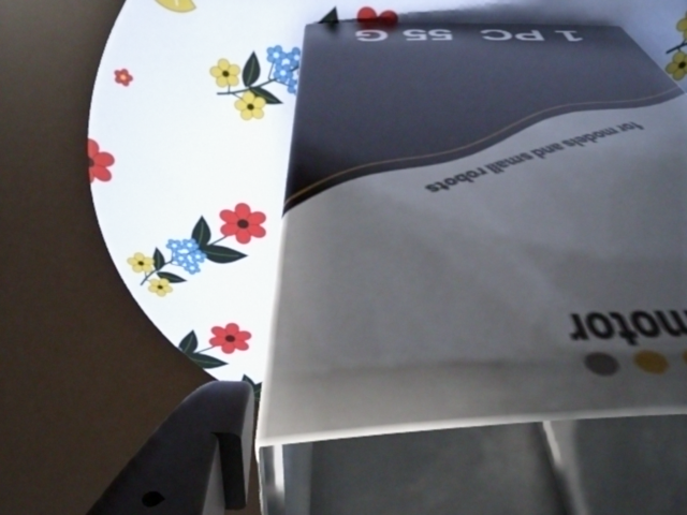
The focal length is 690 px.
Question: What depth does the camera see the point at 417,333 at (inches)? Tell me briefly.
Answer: I'd say 1.5 inches.

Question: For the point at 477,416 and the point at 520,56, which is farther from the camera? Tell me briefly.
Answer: The point at 520,56.

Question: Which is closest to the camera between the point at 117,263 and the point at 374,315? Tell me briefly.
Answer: Pretty sure it's the point at 374,315.

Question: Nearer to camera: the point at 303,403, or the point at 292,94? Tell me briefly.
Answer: It's the point at 303,403.

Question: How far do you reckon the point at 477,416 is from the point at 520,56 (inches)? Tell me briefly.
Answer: About 1.9 inches, straight-line.

